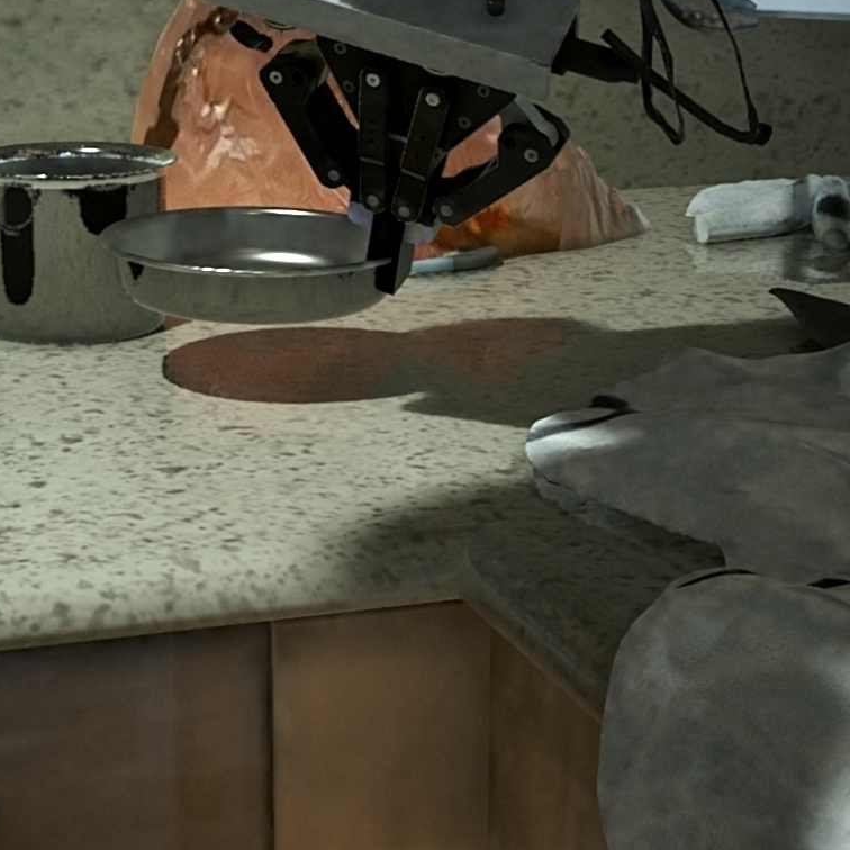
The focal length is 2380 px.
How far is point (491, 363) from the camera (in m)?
1.070
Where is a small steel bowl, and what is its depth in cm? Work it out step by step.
Location: (213, 269)
Edges: (113, 265), (381, 265)
Span in the image = 381 - 113 = 268 px
Physical span: about 11.3 cm
Distance = focal length * physical span / span in the image = 2380 * 11.3 / 268 = 100.4 cm
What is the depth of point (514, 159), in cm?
94.0
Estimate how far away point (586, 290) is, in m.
1.220
